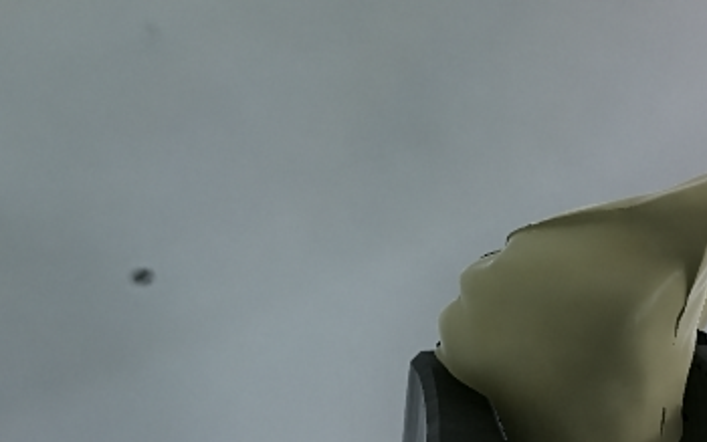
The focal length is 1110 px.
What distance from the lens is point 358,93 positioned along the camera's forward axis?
162mm

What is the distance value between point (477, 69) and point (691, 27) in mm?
32

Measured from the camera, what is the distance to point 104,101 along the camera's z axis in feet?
0.509

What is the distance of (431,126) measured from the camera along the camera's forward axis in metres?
0.165

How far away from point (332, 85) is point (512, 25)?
0.091ft

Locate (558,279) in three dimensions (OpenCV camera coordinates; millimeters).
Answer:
(18, 5, 102)

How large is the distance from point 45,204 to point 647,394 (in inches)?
3.50

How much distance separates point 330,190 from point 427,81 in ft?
0.069

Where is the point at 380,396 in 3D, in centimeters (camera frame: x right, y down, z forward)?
(0.4, 2.6, 16.9)

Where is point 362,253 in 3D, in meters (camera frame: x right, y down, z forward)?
(0.001, 0.005, 0.166)

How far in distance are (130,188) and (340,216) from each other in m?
0.031

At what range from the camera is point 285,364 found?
166mm

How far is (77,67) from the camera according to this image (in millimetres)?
154

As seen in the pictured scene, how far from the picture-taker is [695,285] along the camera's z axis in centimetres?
9.9

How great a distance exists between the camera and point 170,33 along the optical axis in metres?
0.155

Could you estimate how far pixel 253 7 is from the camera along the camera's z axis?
0.157 metres

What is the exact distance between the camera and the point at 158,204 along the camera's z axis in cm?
15.9
